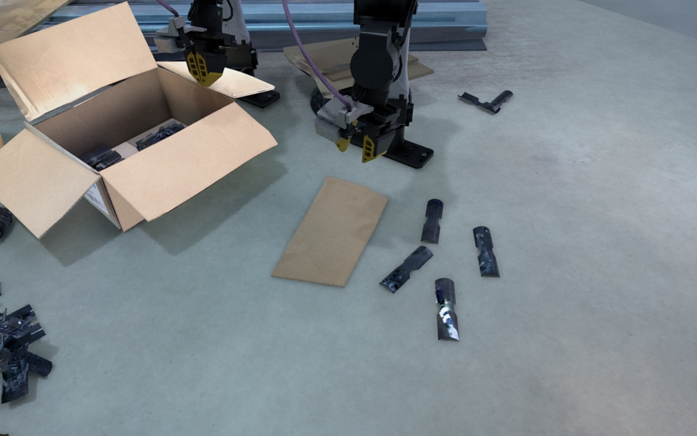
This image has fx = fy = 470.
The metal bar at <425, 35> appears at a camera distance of 58.9 inches.
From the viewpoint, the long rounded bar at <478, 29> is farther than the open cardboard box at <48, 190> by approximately 25.8 inches.
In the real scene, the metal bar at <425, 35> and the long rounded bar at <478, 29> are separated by 6.7 inches, point to point.
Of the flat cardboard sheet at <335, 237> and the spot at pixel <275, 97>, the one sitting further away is the spot at pixel <275, 97>.
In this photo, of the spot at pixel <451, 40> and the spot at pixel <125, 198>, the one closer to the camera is the spot at pixel <125, 198>.
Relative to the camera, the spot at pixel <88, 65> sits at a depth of 40.2 inches.
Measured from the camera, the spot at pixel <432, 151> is 42.2 inches away.
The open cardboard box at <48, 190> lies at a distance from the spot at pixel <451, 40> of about 49.0 inches.
